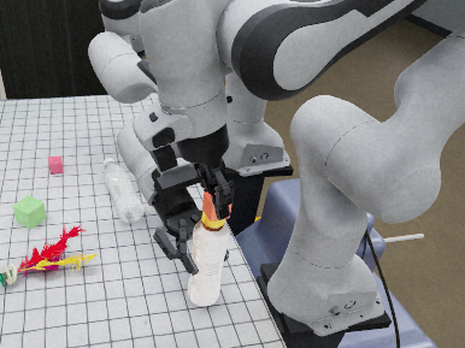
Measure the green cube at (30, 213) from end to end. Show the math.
Physical size ≈ 6.7 cm
Edge pixels: (20, 199), (38, 223)
Size in pixels = sqrt((38 - 20)^2 + (223 - 199)^2) = 30 px
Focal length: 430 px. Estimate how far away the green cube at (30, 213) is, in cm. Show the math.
Depth = focal length * physical size / size in pixels = 430 * 6.7 / 30 = 96.0 cm
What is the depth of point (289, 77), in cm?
44.3
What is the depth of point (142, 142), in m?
0.555
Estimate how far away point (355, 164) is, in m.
0.580
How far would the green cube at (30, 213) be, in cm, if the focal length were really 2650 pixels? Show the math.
Depth = focal length * physical size / size in pixels = 2650 * 6.7 / 30 = 591.8 cm
